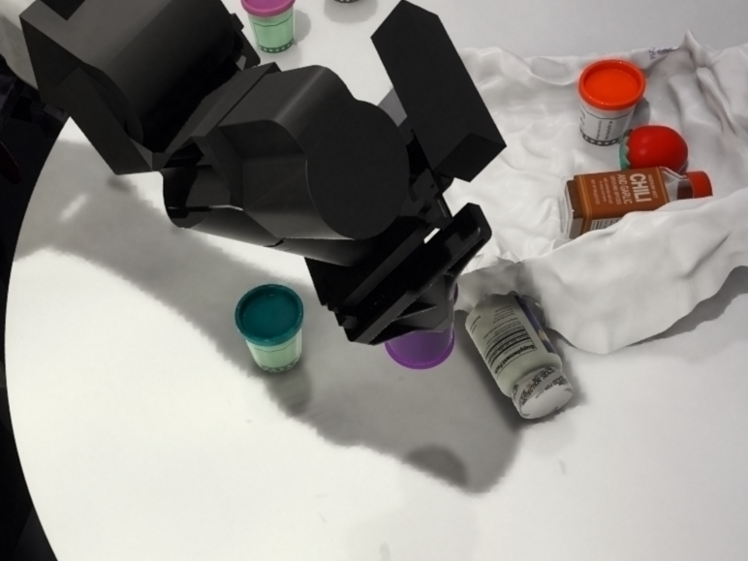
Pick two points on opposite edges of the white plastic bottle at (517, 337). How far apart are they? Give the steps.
Physical size ≈ 4.6 cm
Edge pixels: (483, 357), (540, 325)
Size in pixels = √((540 − 483)² + (357 − 325)²) = 65 px
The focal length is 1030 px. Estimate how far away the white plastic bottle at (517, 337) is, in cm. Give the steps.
Depth = focal length × physical size / size in pixels = 1030 × 4.6 / 65 = 72.9 cm
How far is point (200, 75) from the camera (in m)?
0.46
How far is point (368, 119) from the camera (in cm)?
42.5
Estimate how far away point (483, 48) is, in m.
0.87
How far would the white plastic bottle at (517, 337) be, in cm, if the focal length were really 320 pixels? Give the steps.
Depth = focal length × physical size / size in pixels = 320 × 4.6 / 65 = 22.6 cm
